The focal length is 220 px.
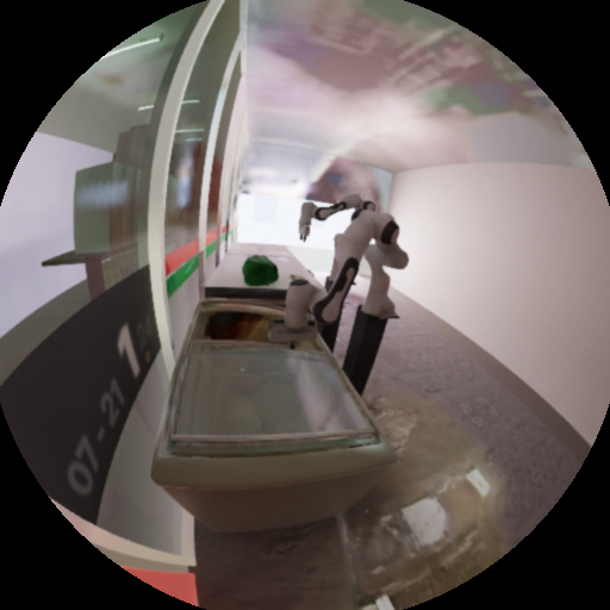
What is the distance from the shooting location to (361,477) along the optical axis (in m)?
0.52

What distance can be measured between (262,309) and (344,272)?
69.0cm

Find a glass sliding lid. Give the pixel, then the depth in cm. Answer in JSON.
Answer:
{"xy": [246, 449], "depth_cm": 45.4}

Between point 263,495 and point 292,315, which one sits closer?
point 263,495

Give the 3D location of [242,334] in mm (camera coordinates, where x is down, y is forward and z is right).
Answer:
(179, 1313, -384)

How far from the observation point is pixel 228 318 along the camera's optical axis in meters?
1.25

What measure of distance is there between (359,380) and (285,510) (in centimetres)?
96.9

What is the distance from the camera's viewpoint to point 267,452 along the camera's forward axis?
46.3 centimetres

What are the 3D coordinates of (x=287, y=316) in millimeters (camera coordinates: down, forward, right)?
(43, 832, -65)

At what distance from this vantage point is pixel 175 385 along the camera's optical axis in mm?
595

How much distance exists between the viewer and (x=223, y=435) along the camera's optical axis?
466 millimetres

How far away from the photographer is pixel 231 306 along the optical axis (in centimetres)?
123.5

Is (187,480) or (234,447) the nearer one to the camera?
(187,480)

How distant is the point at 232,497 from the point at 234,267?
1.65 metres

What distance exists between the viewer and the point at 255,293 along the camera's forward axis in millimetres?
1381

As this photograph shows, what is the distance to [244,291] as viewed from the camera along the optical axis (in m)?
1.36

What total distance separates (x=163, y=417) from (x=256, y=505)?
37.5 cm
